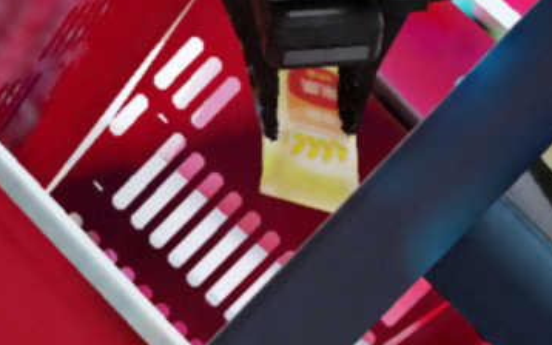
Let me know the depth of the spot at pixel (208, 210). Tell me briefly. Answer: The camera is separated from the spot at pixel (208, 210) by 4.2ft.
How far does the camera sit from the spot at pixel (100, 165)? Tell me briefly. Answer: The camera is separated from the spot at pixel (100, 165) by 4.2ft.
Is the separation between the spot at pixel (449, 171) and the camera under 6ft? True or false? Answer: True.
i need the depth for the spot at pixel (281, 193)
Tell me briefly. Answer: Seen from the camera, the spot at pixel (281, 193) lies at a depth of 3.5ft.
